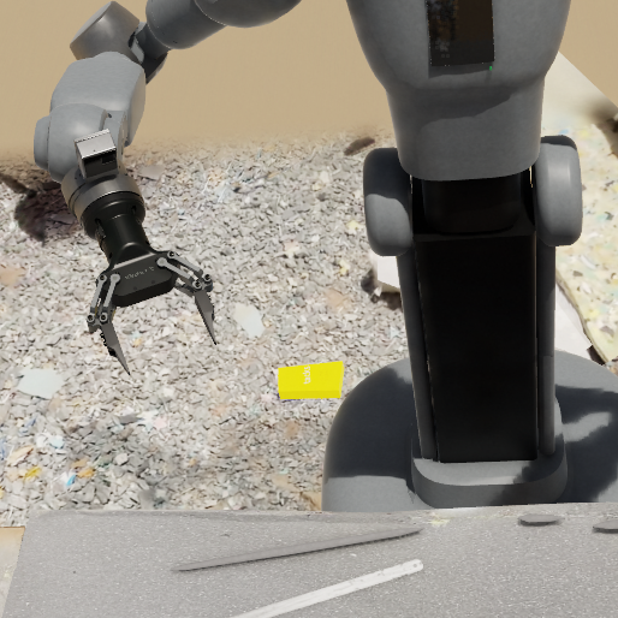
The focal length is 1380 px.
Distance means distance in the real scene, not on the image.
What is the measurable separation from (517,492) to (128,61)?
93.3 cm

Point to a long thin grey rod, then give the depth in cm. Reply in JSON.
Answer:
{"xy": [305, 547], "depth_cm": 134.4}

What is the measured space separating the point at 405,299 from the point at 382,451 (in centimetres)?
50.6

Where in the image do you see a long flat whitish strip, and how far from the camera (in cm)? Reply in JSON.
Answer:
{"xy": [354, 587], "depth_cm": 131.0}

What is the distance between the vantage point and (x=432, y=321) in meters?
1.915

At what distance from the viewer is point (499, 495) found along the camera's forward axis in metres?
2.179

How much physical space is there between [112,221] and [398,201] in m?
0.433

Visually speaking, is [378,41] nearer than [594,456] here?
Yes

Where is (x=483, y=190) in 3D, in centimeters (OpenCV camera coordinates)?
(21.6, -14.6, 171.1)

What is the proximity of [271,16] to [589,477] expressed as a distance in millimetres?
1019

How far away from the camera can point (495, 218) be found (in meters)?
1.744

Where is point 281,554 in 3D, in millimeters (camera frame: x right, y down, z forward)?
(-26, 237, 1343)

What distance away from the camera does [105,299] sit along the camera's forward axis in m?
1.419

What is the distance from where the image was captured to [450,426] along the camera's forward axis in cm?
212.0

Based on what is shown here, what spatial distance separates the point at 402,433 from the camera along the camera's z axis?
235.3 cm

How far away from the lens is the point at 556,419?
2239 millimetres

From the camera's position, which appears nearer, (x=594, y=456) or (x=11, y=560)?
(x=11, y=560)

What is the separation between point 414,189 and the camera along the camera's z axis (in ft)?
5.985
